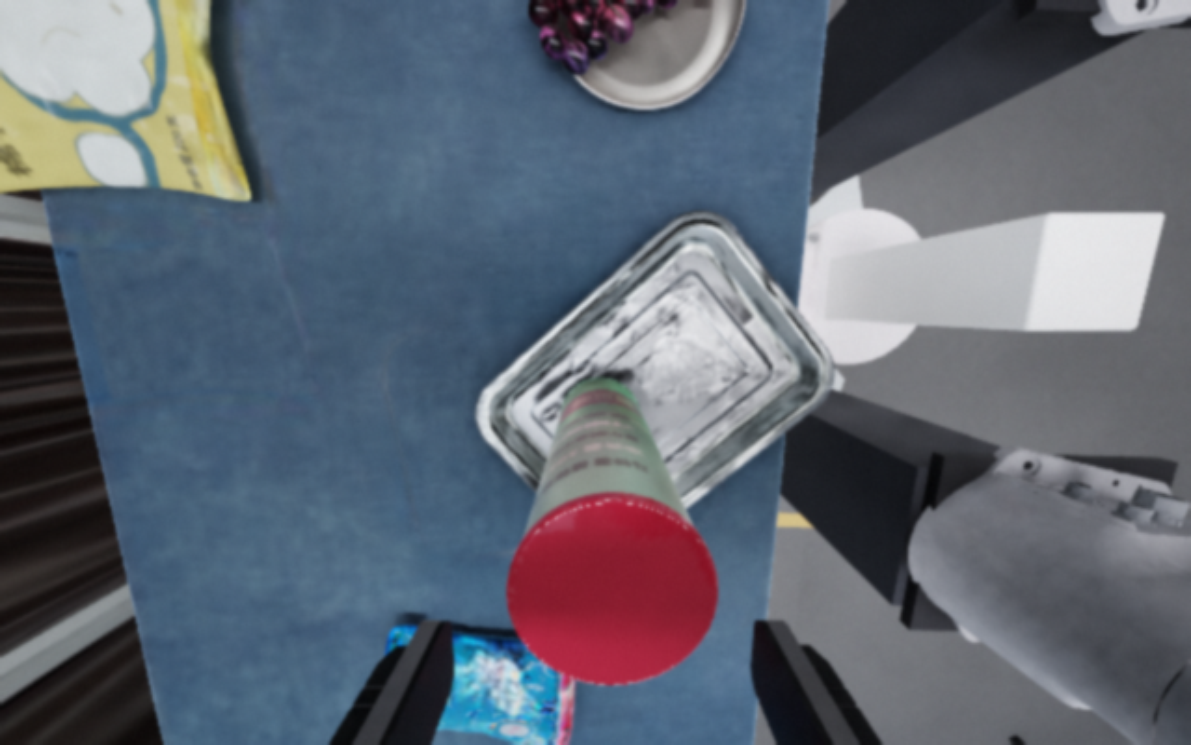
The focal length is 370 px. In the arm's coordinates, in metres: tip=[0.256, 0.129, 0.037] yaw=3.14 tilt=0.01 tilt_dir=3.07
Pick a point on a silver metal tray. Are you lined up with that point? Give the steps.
Silver metal tray: at (711, 339)
Spot straight below the gripper: (601, 601)
Error right in the image ≈ 0.095 m
Error up in the image ≈ 0.066 m
Image right, in the arm's axes = (cos(yaw), sin(yaw)) = (cos(3.14), sin(3.14)) = (-1.000, 0.002)
Image up, in the arm's axes = (-sin(yaw), cos(yaw)) = (-0.002, -1.000)
Move = error right × image right + error up × image up = 0.095 × (-1.000, 0.002) + 0.066 × (-0.002, -1.000) = (-0.095, -0.066) m
New position = tip + move = (0.256, 0.129) + (-0.095, -0.066) = (0.161, 0.063) m
Distance to move = √((-0.095)² + (-0.066)²) = 0.116 m
Lined up (within 0.02 m)? 0.116 ≥ 0.02, so no
